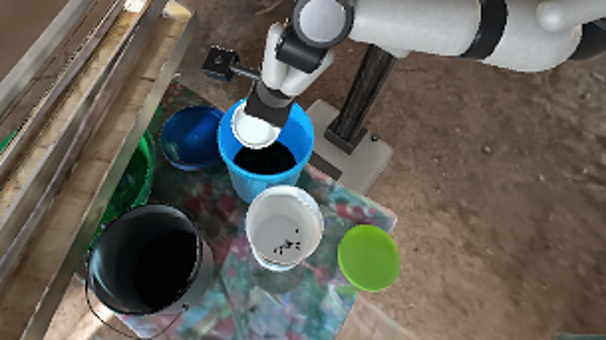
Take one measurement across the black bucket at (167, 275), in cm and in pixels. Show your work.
Real span ≈ 18.7 cm
Opposite edges: (101, 225), (186, 310)
Apparent span = √((186 − 101)² + (310 − 225)²) = 120 px
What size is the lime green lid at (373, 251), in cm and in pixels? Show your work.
Real span ≈ 13.2 cm
Opposite edges: (347, 278), (389, 236)
Apparent span = √((389 − 347)² + (278 − 236)²) = 59 px
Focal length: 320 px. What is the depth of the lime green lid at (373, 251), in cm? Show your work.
Distance = focal length × real span / apparent span = 320 × 13.2 / 59 = 71.6 cm
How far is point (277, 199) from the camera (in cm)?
63.8
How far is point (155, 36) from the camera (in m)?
0.823
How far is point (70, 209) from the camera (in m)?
0.591
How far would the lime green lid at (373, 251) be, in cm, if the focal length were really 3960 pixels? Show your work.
Distance = focal length × real span / apparent span = 3960 × 13.2 / 59 = 886.0 cm
